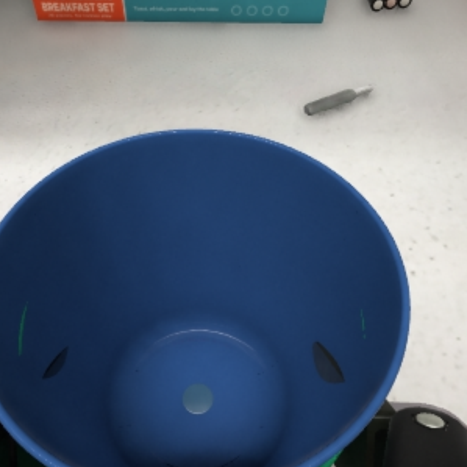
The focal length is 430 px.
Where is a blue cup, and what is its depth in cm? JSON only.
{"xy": [152, 405], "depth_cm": 13.1}
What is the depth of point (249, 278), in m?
0.13
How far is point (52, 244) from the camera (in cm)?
9.9
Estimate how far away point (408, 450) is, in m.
0.06
